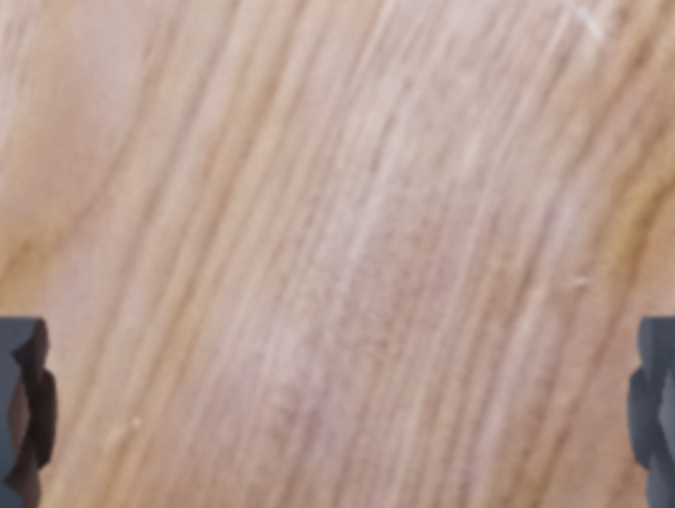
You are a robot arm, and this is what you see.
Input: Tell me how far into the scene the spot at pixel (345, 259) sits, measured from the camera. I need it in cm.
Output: 29.9 cm.
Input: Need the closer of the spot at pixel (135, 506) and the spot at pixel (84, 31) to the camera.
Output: The spot at pixel (84, 31).
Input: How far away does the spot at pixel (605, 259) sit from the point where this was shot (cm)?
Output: 27.7 cm.
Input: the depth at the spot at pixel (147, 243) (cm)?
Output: 31.5 cm.
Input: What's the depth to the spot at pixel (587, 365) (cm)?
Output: 29.1 cm.
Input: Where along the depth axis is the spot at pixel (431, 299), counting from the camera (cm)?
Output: 29.6 cm.
